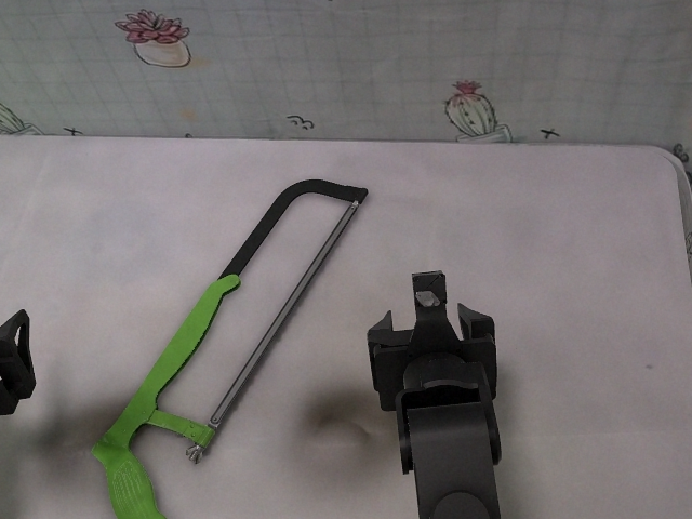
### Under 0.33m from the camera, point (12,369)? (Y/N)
N

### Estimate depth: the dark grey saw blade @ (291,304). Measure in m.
0.815m

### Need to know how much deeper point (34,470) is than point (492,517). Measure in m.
0.232m

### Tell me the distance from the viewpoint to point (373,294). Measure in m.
0.823m

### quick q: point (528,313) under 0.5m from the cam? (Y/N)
N

